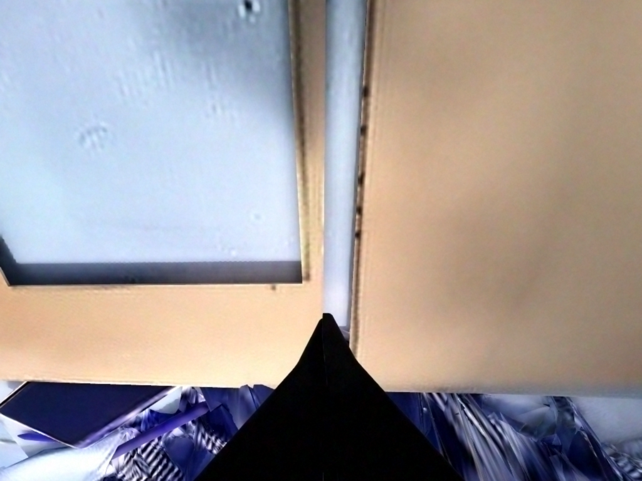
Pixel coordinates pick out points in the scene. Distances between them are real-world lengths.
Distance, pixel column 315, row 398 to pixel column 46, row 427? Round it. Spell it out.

thirteen inches

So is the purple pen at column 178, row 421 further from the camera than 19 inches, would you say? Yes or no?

no

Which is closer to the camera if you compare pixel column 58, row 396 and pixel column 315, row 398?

pixel column 315, row 398

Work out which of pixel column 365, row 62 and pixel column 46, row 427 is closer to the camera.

pixel column 365, row 62

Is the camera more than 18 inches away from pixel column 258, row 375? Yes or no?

no

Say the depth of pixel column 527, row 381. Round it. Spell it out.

nine inches

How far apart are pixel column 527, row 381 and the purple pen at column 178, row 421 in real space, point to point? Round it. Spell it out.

eleven inches

